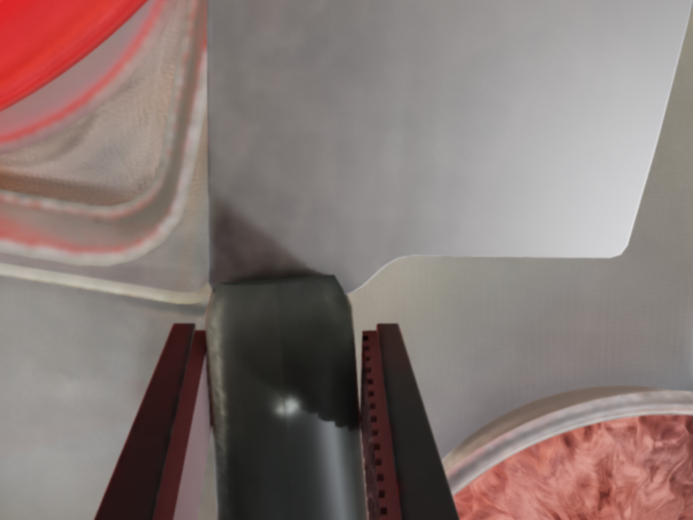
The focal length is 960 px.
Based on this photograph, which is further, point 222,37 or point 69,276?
point 69,276

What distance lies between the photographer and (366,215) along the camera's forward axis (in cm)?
18.0

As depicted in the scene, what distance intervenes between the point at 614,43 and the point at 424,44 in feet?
0.109

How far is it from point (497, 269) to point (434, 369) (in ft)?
0.143

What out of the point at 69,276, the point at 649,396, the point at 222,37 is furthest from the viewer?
the point at 69,276

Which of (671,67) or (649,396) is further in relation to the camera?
(649,396)

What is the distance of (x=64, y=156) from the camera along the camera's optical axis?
0.343m

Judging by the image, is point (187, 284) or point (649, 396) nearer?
point (649, 396)

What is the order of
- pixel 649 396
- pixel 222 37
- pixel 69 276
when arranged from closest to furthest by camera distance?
pixel 222 37, pixel 649 396, pixel 69 276

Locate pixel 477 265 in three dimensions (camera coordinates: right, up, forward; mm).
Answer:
(45, -2, 334)

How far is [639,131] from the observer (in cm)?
17.7

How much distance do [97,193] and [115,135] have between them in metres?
0.023

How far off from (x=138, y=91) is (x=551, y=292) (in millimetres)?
162

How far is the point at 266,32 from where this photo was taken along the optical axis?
161 millimetres

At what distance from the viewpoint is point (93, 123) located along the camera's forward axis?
34.0 cm

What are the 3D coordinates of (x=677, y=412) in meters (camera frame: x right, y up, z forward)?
(0.101, -0.047, 0.300)

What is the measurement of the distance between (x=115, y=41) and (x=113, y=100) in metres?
0.032

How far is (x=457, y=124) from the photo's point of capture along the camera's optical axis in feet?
0.568

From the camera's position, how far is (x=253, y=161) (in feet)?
0.566

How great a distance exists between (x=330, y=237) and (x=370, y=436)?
37 mm

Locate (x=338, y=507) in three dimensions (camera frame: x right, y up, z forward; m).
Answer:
(-0.002, -0.053, 0.207)

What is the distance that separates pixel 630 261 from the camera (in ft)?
1.118

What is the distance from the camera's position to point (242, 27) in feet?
0.527
